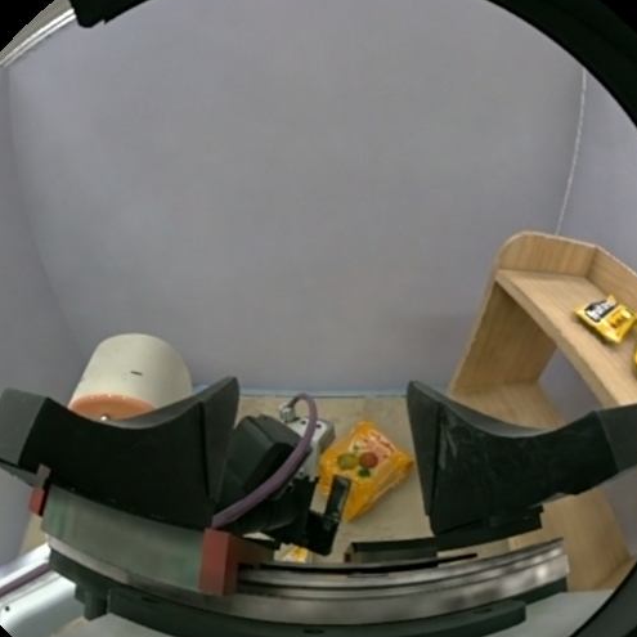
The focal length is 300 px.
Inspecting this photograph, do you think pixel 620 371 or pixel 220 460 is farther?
pixel 620 371

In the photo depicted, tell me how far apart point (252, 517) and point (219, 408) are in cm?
16.1

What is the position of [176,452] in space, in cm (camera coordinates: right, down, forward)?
(-4.7, 4.3, 8.4)

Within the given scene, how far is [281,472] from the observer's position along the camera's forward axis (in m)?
0.156

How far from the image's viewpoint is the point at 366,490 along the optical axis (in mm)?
440

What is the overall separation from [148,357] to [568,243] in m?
0.673

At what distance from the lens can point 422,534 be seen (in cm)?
41.7

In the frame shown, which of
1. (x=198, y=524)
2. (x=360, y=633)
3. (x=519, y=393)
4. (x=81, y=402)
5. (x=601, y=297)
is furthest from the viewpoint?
(x=519, y=393)

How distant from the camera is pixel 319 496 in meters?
0.493

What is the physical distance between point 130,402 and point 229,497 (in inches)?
11.29

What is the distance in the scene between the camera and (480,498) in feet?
0.225

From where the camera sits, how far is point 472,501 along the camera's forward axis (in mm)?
73

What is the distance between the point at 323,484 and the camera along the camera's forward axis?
0.481 meters

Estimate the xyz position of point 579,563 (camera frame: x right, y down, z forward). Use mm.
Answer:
(328, 300, 175)

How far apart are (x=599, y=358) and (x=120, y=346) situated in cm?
67.5

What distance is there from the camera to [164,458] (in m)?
0.076
